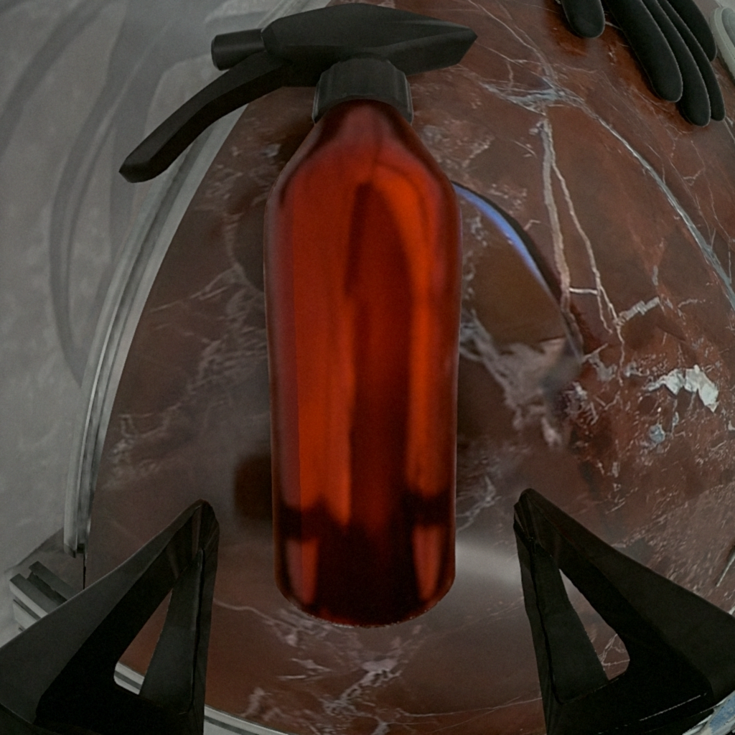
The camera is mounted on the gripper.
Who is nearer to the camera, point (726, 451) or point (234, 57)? point (234, 57)
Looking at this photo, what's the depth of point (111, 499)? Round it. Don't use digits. eleven centimetres
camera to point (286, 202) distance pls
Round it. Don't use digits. seven centimetres
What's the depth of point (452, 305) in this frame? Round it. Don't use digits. seven centimetres
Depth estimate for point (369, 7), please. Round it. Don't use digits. seven centimetres
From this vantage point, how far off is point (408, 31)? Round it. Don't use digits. seven centimetres
